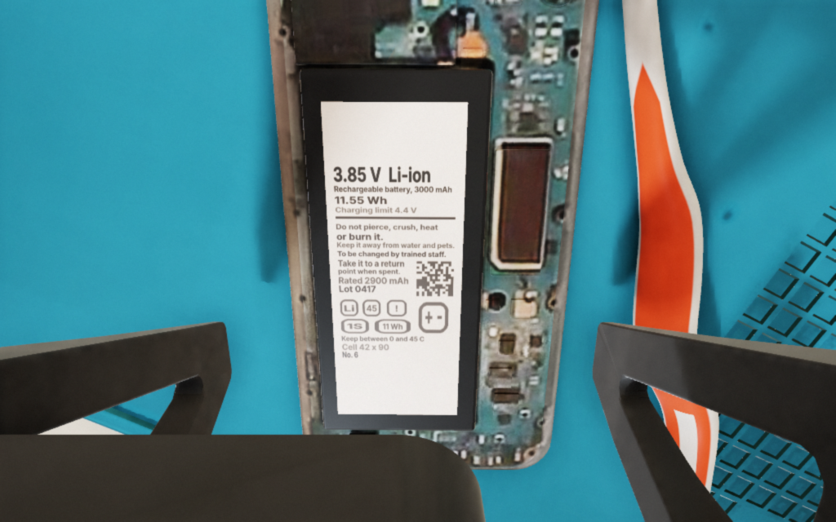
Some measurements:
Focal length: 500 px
The side offset from the fingertips to point 85,295 works out to 8.4 centimeters to the left.
The side offset from the fingertips to point 756,121 works out to 7.8 centimeters to the right.
The side offset from the fingertips to point 89,19 works out to 6.9 centimeters to the left.
Aiming the end effector at point 89,19 requires, in the camera image, a move up.
Along the tool axis, point 85,295 sits beyond the tool tip by 1.5 centimeters.
